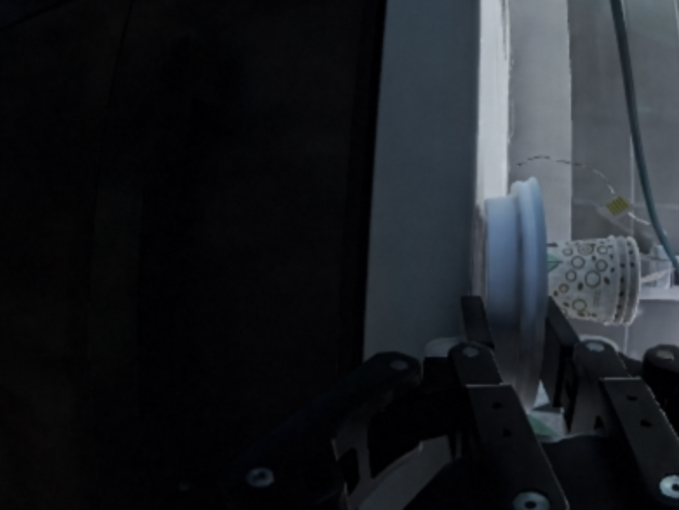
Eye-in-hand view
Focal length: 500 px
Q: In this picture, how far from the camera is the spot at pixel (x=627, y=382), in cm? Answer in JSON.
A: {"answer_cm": 9.1}
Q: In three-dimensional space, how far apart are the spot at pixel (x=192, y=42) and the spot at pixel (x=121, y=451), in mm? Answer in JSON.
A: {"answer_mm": 196}
